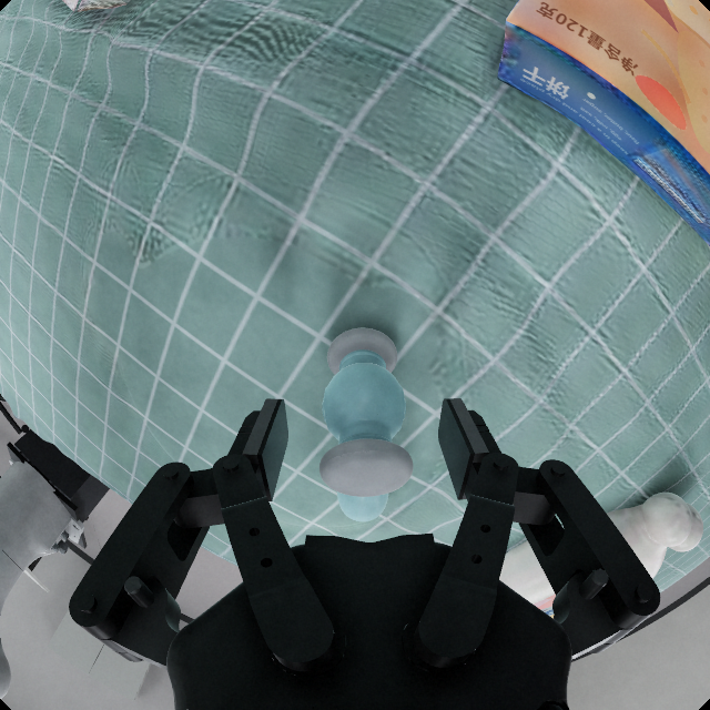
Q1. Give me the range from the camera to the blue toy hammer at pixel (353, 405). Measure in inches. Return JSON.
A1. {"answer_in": 5.0}

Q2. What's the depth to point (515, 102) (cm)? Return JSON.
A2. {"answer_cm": 10.8}

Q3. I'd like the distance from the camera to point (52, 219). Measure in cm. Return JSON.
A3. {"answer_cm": 16.1}

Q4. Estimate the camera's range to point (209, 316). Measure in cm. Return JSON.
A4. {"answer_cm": 17.9}

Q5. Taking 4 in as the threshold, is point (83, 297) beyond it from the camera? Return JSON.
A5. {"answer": true}

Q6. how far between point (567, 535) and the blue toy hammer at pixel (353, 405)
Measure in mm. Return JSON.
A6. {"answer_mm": 86}

